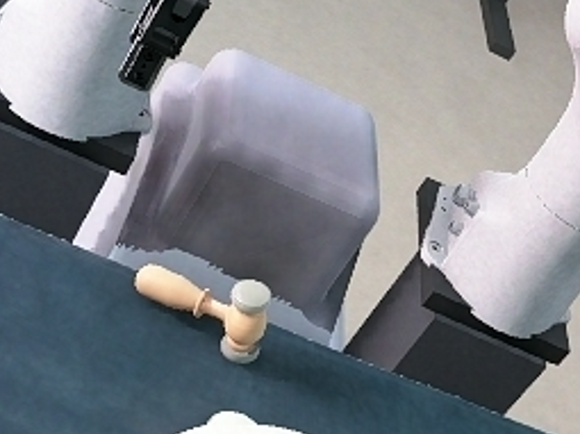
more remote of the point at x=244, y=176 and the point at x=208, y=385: The point at x=244, y=176.
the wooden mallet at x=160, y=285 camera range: 116.5 centimetres.
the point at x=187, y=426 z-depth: 109.5 centimetres.
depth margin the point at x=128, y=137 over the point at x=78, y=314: 17.7 centimetres.
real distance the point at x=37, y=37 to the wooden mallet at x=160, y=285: 25.7 centimetres.
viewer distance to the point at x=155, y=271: 117.1 centimetres.
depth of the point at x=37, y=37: 123.5 centimetres.
